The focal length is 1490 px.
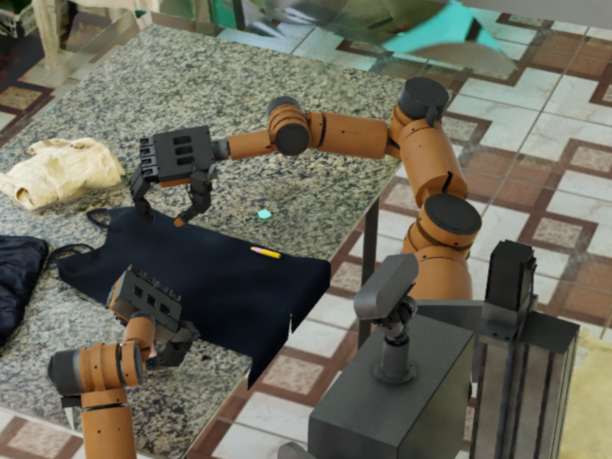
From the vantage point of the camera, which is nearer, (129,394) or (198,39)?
(129,394)

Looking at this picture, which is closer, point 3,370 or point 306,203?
point 3,370

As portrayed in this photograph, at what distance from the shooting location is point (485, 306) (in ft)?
7.524

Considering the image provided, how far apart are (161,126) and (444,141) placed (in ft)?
2.841

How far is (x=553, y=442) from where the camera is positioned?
2385 millimetres

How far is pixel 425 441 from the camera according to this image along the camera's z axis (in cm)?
247.3

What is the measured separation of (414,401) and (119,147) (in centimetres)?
133.7

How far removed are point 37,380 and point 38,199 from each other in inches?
23.38

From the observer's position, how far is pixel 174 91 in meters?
3.743

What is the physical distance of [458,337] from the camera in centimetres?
256.8

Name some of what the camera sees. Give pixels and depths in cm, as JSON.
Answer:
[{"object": "folded beige garment", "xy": [72, 168], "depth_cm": 335.8}]

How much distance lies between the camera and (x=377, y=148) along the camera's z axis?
3.111 meters

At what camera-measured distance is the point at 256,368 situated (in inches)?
113.34

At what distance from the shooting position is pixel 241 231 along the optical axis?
10.593 feet

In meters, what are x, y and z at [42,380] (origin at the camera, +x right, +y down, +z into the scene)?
(-0.494, 0.283, 2.799)

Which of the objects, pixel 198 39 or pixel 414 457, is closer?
pixel 414 457

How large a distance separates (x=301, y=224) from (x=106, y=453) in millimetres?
937

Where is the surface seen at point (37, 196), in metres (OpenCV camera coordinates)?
(-0.590, -0.072, 3.272)
